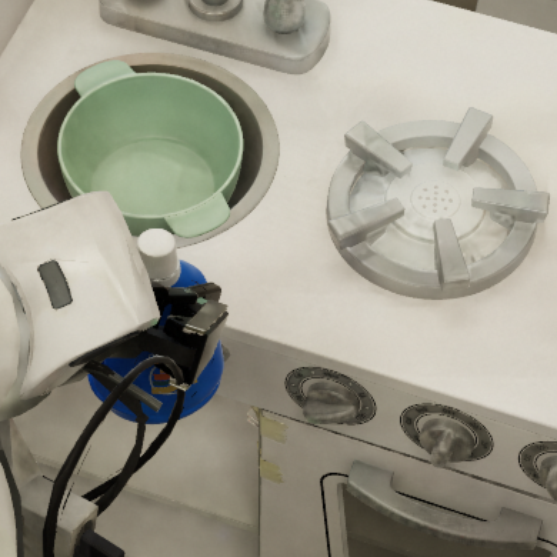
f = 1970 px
distance camera the oven knob at (444, 432)
a) 3.1 meters
b) 1.9 meters
c) 1.2 meters
d) 0.7 meters
Answer:
c
What's the spatial distance between the light green pan at (176, 120) and the oven knob at (444, 432)? Round it.
Answer:
0.3 meters
What's the distance to point (56, 136) from the camera position?
a) 1.3 meters
b) 2.4 meters
Answer:
a
Length of the straight line joining point (253, 110) and point (556, 509)? Round it.
Answer:
0.3 meters
